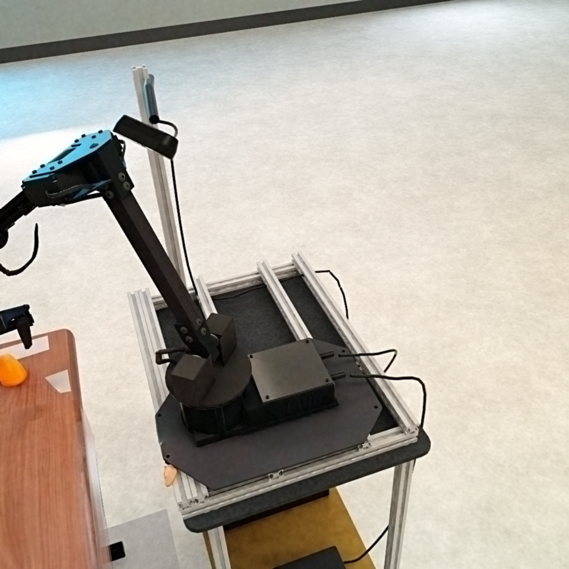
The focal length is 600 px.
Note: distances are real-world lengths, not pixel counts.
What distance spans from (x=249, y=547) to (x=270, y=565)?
57 mm

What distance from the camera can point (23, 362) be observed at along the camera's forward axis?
920mm

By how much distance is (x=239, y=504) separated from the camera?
0.74 m

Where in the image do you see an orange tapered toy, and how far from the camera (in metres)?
(10,378), 0.872 metres

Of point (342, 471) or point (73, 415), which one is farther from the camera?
point (73, 415)

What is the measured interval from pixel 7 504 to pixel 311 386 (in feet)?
1.29

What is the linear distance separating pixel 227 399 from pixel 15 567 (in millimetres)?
291

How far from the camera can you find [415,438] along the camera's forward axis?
2.610 ft

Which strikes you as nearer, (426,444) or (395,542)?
(426,444)

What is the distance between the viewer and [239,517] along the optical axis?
726 millimetres

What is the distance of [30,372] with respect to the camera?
90.2cm

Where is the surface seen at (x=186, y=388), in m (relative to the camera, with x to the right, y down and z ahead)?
(-0.111, 0.117, 0.678)

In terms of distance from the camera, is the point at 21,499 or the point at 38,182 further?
the point at 21,499

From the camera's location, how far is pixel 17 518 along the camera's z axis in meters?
0.71

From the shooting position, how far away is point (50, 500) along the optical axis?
72.4cm

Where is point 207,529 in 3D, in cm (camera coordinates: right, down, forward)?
(-9.2, 29.2, 71.8)

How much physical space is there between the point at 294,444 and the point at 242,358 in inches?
4.86

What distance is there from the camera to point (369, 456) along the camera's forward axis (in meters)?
0.78
